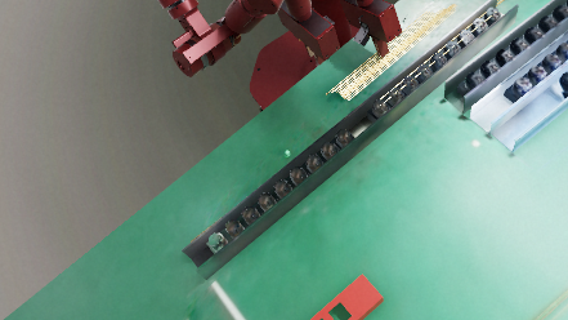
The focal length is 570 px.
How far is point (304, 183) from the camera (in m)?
1.153
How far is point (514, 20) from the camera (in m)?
1.297
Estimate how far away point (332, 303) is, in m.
1.047
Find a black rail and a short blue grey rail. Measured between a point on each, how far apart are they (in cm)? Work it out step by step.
Black rail: at (271, 199), depth ≈ 114.9 cm
Short blue grey rail: at (545, 61), depth ≈ 118.1 cm
Gap in the image plane ≈ 63.9 cm
Depth gap = 118.1 − 114.9 = 3.2 cm
Total distance = √(gap in the image plane² + depth gap²) = √(63.9² + 3.2²) = 64.0 cm
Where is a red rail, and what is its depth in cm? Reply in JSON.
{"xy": [359, 307], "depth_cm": 103.4}
